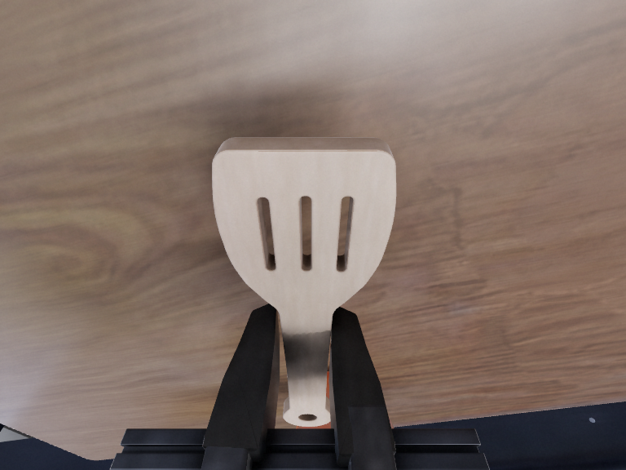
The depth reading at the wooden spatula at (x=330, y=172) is 0.065 m.
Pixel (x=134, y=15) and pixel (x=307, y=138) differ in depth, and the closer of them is pixel (x=307, y=138).
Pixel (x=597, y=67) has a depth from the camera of 0.101 m.
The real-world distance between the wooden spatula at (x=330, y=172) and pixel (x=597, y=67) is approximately 0.106 m.
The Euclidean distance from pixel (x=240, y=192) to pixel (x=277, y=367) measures 0.068 m.
